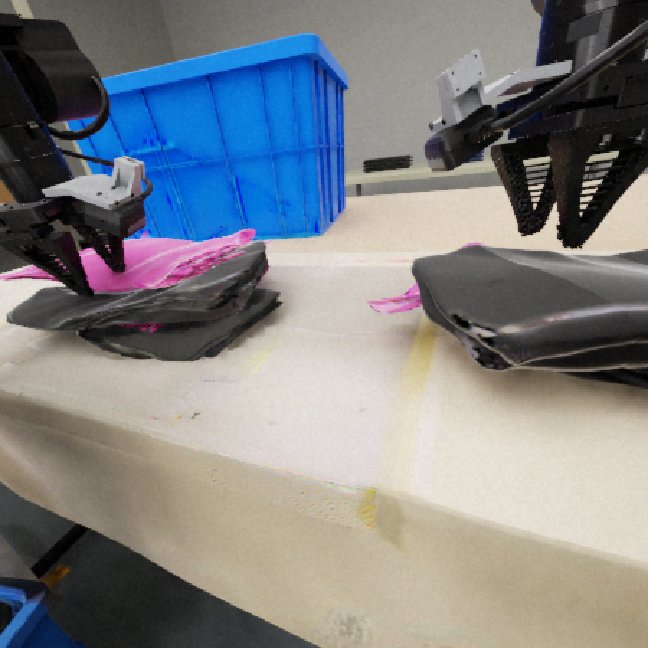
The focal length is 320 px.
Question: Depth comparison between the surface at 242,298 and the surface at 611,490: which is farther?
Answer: The surface at 242,298 is the farther one.

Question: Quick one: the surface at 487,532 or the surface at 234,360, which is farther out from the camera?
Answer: Probably the surface at 234,360.

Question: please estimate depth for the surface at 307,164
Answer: Somewhere near 64.4 cm.

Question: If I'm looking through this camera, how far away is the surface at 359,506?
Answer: About 16.4 cm.

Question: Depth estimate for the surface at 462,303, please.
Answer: It's about 18.4 cm away.

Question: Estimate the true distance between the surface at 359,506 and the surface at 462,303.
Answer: Straight line: 12.7 cm.

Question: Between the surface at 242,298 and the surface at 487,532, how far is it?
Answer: About 26.8 cm apart.

